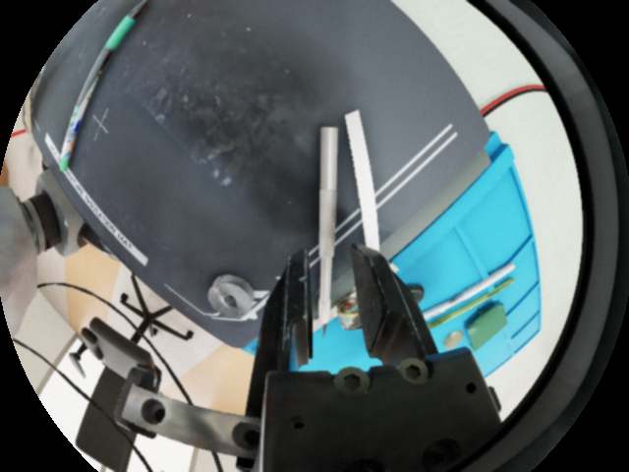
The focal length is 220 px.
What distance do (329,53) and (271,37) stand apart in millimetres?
30

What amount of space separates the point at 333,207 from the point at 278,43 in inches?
3.52

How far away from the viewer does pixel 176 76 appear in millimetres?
80

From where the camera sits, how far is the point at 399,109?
0.093m

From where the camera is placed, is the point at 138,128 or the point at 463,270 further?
the point at 463,270

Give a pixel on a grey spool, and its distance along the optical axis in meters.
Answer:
(225, 284), 0.123 meters

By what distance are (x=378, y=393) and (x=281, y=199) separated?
10.0 cm

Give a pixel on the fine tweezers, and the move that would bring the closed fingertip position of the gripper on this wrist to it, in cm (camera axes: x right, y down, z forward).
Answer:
(364, 195), offset (1.8, -2.7, 0.0)

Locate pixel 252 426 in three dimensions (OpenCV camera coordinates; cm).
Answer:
(-1.2, 3.6, 2.9)

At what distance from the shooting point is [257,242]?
0.122 meters

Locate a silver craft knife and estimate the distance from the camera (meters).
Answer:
(330, 138), 0.093 meters

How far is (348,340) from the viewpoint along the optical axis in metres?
0.187

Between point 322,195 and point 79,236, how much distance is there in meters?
0.392

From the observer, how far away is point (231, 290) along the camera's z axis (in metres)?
0.125

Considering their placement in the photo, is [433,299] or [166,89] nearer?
[166,89]

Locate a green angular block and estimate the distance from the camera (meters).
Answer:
[491,316], 0.175 meters

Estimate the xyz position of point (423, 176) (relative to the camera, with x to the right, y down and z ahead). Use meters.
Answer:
(0.060, -0.033, 0.108)

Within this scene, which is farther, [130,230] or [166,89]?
[130,230]

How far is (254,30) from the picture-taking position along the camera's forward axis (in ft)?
0.241

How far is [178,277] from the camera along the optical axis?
131 mm

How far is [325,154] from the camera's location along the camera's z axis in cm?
9.6
